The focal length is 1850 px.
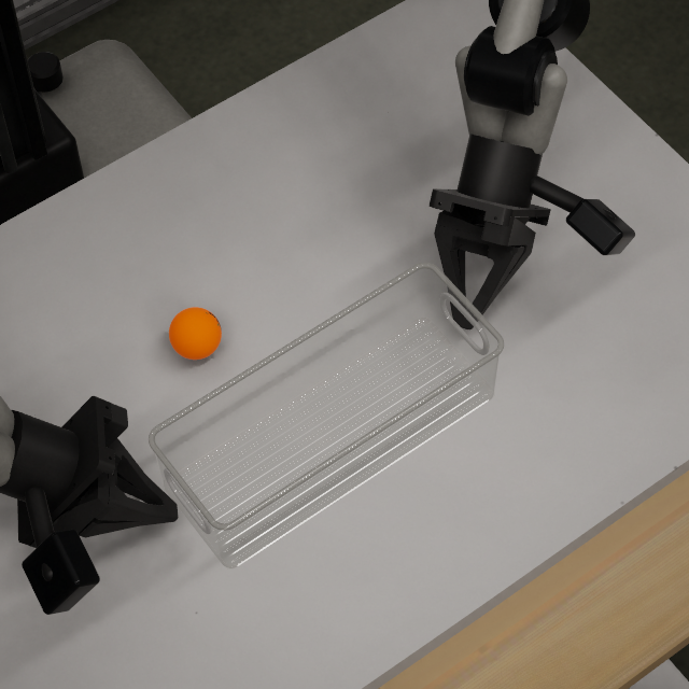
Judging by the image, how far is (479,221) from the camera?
56.62 inches

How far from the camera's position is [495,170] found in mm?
1378

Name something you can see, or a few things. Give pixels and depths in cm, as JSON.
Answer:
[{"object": "orange ping pong ball", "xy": [204, 339], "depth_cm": 140.9}, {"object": "clear plastic bin", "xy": [338, 382], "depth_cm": 142.2}]

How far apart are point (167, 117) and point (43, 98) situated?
14.7 centimetres

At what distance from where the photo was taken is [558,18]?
4.433 ft

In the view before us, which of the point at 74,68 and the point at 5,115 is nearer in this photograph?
the point at 5,115

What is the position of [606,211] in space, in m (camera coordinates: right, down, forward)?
(0.194, -0.099, 1.372)

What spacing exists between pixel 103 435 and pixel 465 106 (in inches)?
14.71

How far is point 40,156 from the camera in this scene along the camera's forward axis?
77.46 inches

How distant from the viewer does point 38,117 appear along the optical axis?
6.300ft

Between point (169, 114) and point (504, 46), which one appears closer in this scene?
point (504, 46)

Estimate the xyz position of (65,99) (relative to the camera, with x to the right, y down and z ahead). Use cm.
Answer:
(-32.0, -28.1, 212.4)

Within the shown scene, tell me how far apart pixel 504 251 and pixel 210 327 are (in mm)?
231

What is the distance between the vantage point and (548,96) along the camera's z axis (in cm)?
135.1

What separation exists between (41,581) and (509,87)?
19.03 inches

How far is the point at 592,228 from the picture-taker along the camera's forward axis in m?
1.359

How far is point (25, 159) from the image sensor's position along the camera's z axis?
1.971m

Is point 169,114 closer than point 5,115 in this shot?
No
